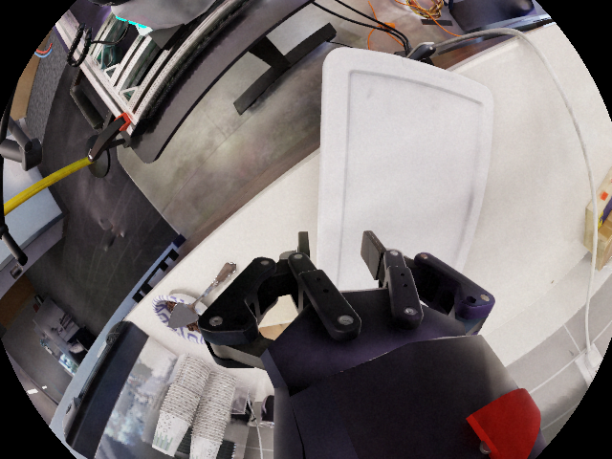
Input: If the end effector wanted to touch the spatula located at (182, 317), how should it shift along each of its own axes?
Options: right: 24.2 centimeters; up: 20.4 centimeters; forward: 11.1 centimeters | right: 24.2 centimeters; down: 20.4 centimeters; forward: 11.1 centimeters | left: 24.2 centimeters; down: 20.4 centimeters; forward: 11.1 centimeters | left: 24.2 centimeters; up: 20.4 centimeters; forward: 11.1 centimeters
Output: left: 24.2 centimeters; down: 20.4 centimeters; forward: 11.1 centimeters
Input: What's the distance between the gripper's fingertips and the point at (493, 213)?
Options: 51.5 centimeters | 26.6 centimeters | 99.8 centimeters
Output: 26.6 centimeters
Input: distance gripper fingertips→the point at (196, 32)?
Options: 32.9 centimeters | 18.5 centimeters
Output: 32.9 centimeters
Input: how far do my fingers have to go to hit the point at (116, 99), each way
Options: right: 34.4 centimeters; down: 19.2 centimeters; forward: 16.9 centimeters | left: 34.4 centimeters; down: 19.2 centimeters; forward: 16.9 centimeters | left: 34.4 centimeters; up: 19.2 centimeters; forward: 16.9 centimeters | right: 34.4 centimeters; up: 19.2 centimeters; forward: 16.9 centimeters
Output: left: 34.4 centimeters; up: 19.2 centimeters; forward: 16.9 centimeters
